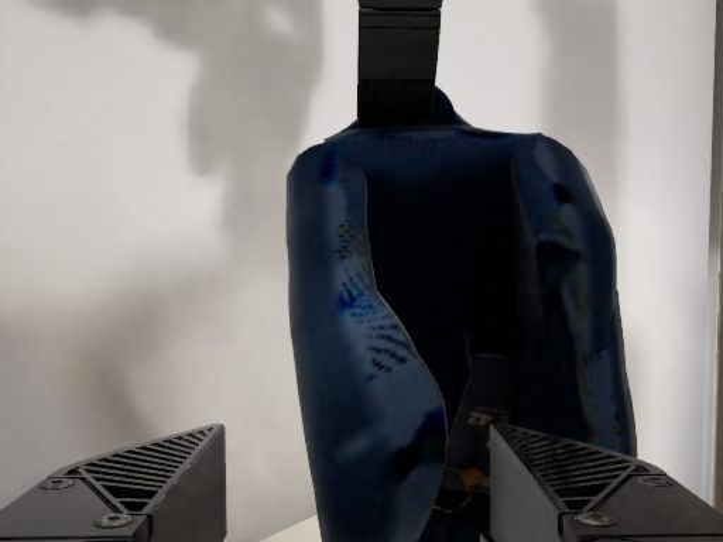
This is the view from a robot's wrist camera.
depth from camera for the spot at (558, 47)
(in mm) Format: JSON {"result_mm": 659}
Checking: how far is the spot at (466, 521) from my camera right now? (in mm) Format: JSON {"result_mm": 366}
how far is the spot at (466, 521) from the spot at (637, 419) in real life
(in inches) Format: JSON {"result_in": 20.4}
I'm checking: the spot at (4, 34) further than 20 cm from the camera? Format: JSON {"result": true}
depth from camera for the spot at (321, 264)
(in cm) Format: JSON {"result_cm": 22.3}
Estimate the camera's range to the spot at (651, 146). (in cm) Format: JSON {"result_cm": 76.1}
